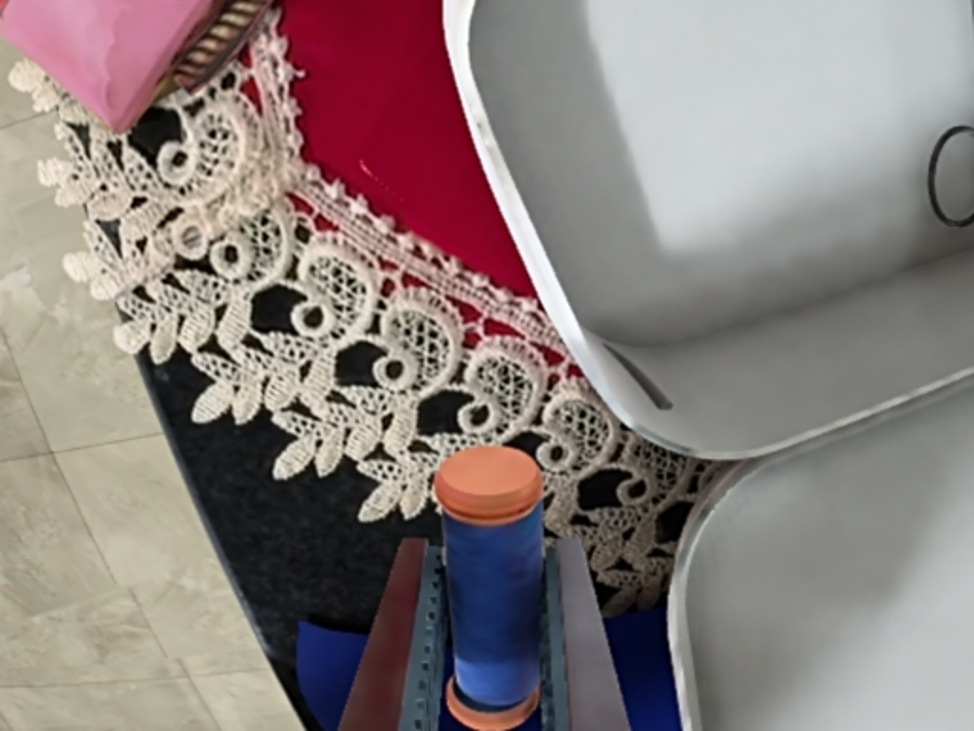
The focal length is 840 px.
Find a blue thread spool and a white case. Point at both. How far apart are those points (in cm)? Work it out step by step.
Blue thread spool: at (486, 560), depth ≈ 13.7 cm
White case: at (701, 135), depth ≈ 20.6 cm
Offset in the image plane ≈ 9.7 cm
Depth offset = 20.6 - 13.7 = 6.9 cm
Total distance = √(offset in the image plane² + depth offset²) = √(9.7² + 6.9²) = 11.9 cm
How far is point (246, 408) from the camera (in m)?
0.22
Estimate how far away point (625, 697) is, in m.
0.25
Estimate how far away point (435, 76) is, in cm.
20.2
